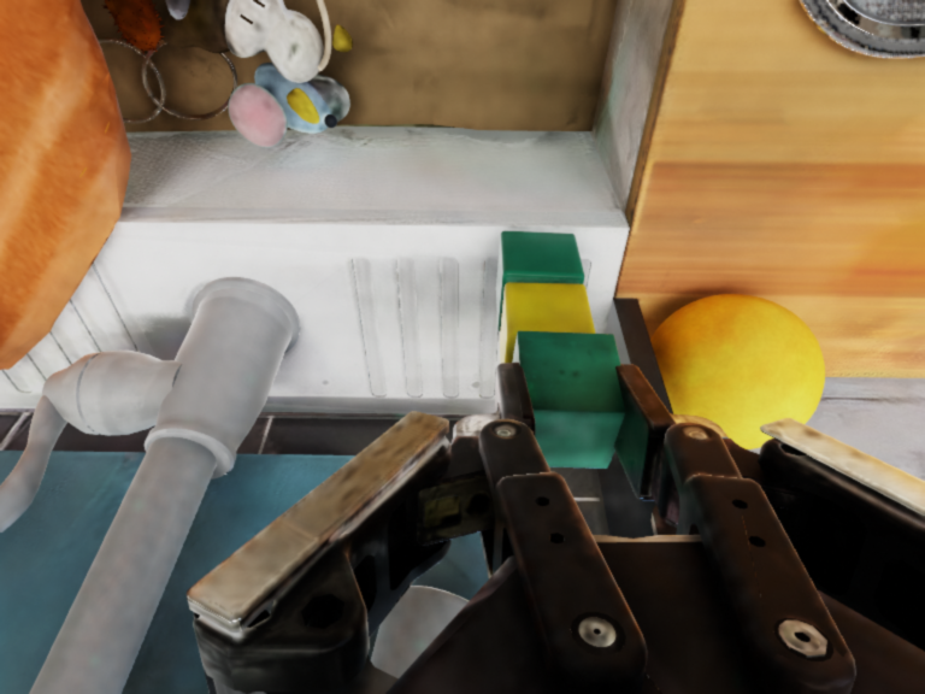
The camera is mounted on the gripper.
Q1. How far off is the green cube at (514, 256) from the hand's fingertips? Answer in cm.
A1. 6.3 centimetres.

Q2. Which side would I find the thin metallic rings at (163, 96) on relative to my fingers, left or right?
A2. Left.

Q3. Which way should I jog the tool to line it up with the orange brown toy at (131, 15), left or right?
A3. Left.

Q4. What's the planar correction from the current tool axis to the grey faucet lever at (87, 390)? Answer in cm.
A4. Left 16.7 centimetres / down 1.7 centimetres.

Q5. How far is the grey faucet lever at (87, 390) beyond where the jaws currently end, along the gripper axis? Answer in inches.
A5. 1.2 inches.

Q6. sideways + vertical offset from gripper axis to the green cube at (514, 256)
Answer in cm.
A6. Left 1.2 centimetres / up 2.7 centimetres.

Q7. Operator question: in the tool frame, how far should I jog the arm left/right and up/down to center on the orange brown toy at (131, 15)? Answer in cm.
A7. Left 16.1 centimetres / up 11.1 centimetres.

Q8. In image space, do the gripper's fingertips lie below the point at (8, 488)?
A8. No.

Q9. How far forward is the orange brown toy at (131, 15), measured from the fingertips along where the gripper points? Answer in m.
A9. 0.102 metres.

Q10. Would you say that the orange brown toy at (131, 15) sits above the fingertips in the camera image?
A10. Yes.

